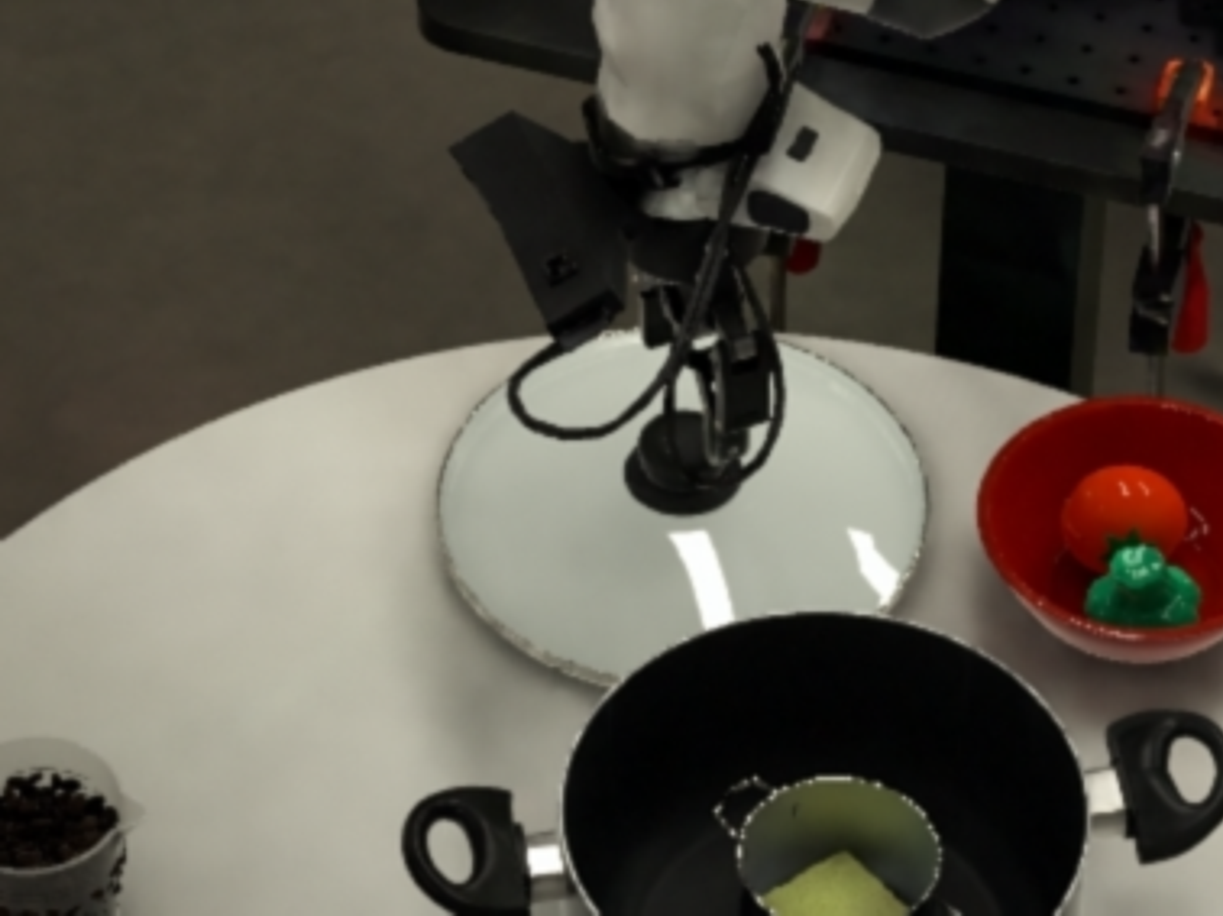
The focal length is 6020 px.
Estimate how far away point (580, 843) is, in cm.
280.2
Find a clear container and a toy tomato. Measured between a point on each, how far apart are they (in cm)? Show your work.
Clear container: at (17, 888), depth ≈ 272.2 cm
Toy tomato: at (1088, 519), depth ≈ 295.5 cm
Gap across the image ≈ 51.0 cm
Depth gap = 295.5 - 272.2 = 23.3 cm
Total distance = √(gap across the image² + depth gap²) = √(51.0² + 23.3²) = 56.1 cm
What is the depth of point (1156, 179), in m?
3.014
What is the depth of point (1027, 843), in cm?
284.1
